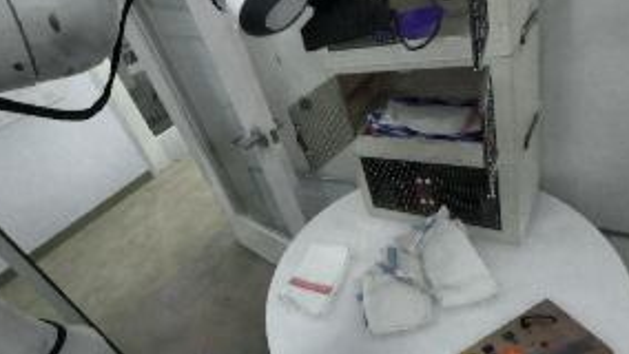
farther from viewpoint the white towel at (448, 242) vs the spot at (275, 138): the spot at (275, 138)
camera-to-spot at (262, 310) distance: 206.1 cm
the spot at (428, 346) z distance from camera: 86.9 cm
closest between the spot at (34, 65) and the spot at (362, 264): the spot at (34, 65)
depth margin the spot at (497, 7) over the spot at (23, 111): 37.4 cm
